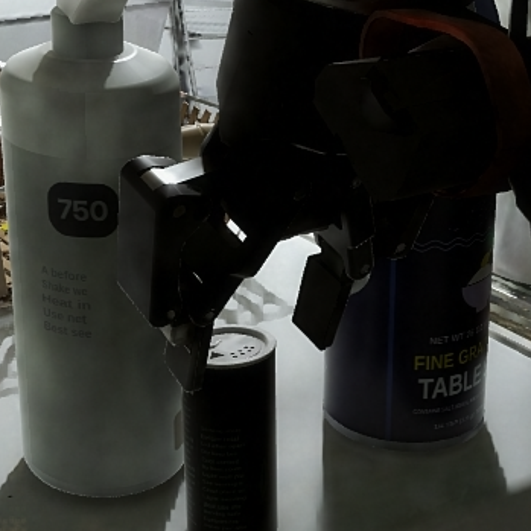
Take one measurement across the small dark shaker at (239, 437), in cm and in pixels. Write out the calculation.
Actual size ≈ 4.0 cm
Endpoints: (182, 438), (276, 437)
Size in pixels = √((276 - 182)² + (438 - 437)²) = 94 px
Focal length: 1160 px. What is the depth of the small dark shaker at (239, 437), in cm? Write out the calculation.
Depth = focal length · actual size / size in pixels = 1160 · 4.0 / 94 = 49.4 cm
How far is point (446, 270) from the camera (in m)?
0.56
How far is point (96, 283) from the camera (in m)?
0.51
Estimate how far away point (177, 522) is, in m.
0.53
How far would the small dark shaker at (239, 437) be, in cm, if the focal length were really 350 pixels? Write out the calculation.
Depth = focal length · actual size / size in pixels = 350 · 4.0 / 94 = 14.9 cm
